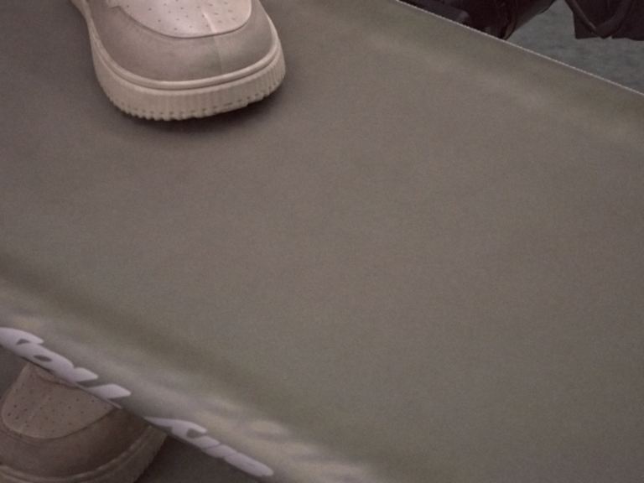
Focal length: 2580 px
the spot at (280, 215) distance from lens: 95 centimeters
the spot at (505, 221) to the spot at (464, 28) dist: 13 centimeters
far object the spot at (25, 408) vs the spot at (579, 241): the spot at (25, 408)
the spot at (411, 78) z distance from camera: 103 centimeters
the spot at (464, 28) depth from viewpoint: 105 centimeters
